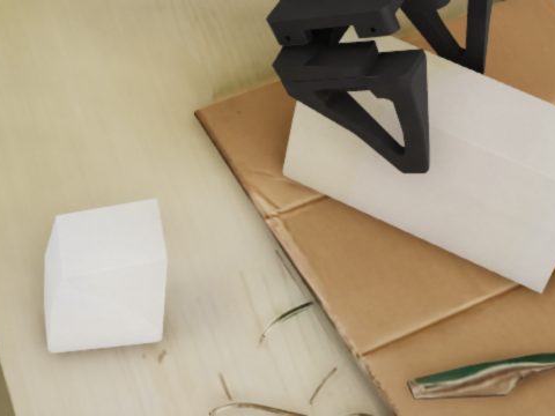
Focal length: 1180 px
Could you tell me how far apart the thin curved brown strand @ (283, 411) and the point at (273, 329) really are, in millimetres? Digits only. 46
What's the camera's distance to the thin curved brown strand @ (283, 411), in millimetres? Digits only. 555
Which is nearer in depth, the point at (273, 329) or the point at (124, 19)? point at (273, 329)
